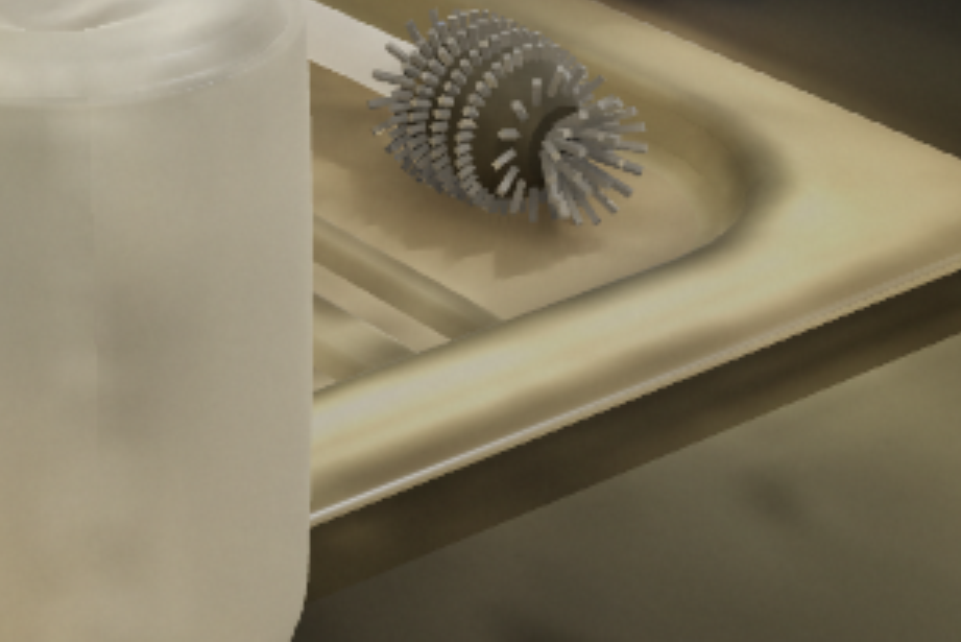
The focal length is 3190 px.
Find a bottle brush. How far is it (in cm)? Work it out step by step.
Pixel: (493, 101)
Edge pixels: (425, 181), (497, 14)
Apparent span = √((497 − 425)² + (181 − 14)²) = 182 px
Real span ≈ 3.1 cm
Depth = focal length × real span ÷ apparent span = 3190 × 3.1 ÷ 182 = 54.3 cm
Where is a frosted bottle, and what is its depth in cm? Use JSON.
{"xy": [101, 220], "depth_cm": 31.5}
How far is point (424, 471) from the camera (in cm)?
44.1
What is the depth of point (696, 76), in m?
0.572
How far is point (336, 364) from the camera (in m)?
0.486
